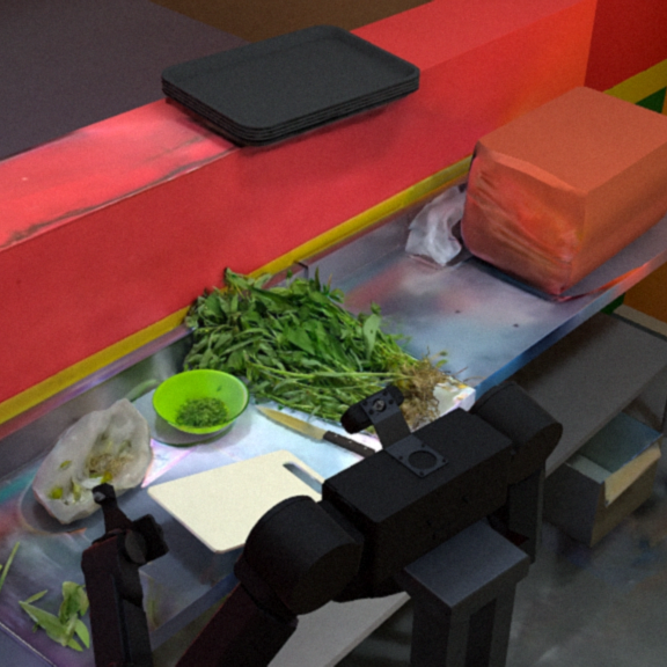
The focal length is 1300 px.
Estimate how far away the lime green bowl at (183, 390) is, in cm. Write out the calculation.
Real size ≈ 18.1 cm
Edges: (151, 401), (248, 401)
Apparent size = 248 − 151 = 97 px
Distance = focal length × real size ÷ apparent size = 1300 × 18.1 ÷ 97 = 242.6 cm
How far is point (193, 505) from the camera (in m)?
2.203
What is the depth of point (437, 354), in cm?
275.8
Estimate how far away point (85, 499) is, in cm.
230.2
